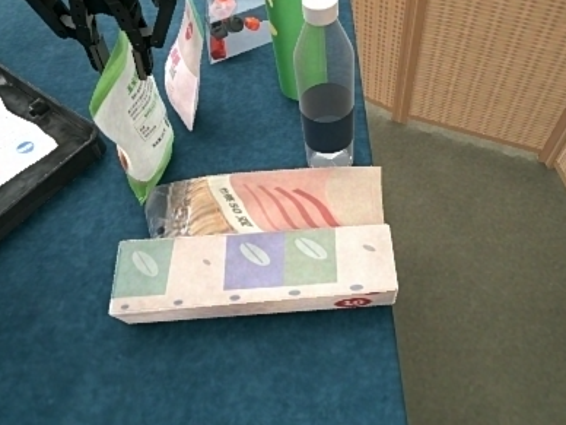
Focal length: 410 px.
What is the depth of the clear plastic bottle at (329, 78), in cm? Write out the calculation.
Actual span ≈ 5.5 cm
Edges: (296, 78), (354, 78)
Apparent span = 354 - 296 = 58 px
Distance from the camera = focal length · actual span / apparent span = 410 · 5.5 / 58 = 38.9 cm
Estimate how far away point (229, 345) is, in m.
0.415
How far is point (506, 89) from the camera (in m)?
1.252
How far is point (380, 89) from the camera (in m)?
1.482
